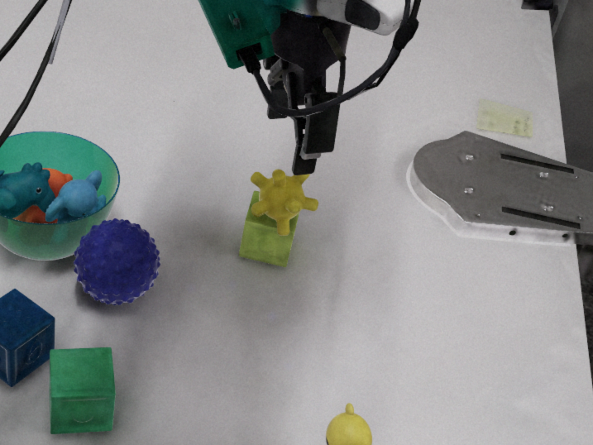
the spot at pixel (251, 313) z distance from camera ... 1005 mm
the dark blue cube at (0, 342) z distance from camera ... 851 mm
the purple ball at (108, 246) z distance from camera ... 930 mm
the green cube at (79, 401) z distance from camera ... 831 mm
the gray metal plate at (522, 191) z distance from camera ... 1212 mm
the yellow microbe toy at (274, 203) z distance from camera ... 1002 mm
